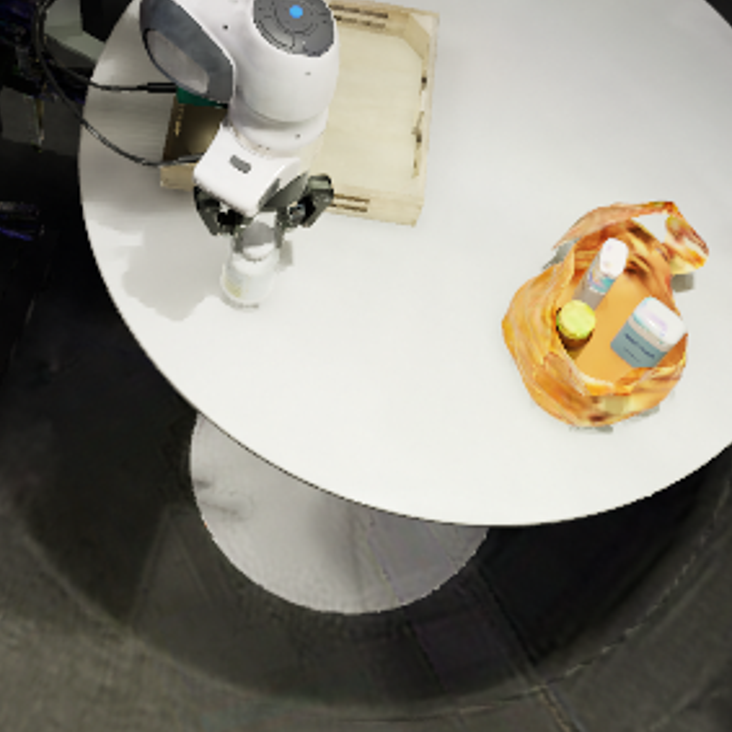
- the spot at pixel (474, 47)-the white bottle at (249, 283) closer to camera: The white bottle at (249, 283).
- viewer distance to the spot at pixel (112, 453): 2.49 meters.
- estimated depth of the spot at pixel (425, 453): 1.41 meters.
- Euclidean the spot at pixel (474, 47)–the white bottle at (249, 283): 0.50 meters.
